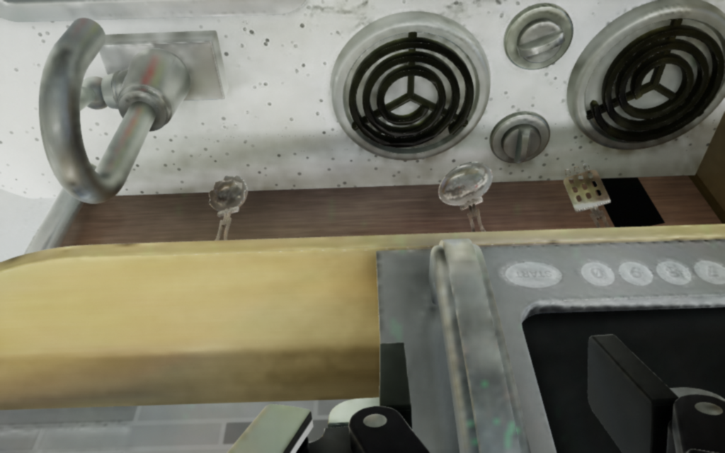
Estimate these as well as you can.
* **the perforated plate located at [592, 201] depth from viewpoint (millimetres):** 446
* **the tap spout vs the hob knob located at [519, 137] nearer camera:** tap spout
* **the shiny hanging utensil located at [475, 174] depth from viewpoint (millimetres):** 461
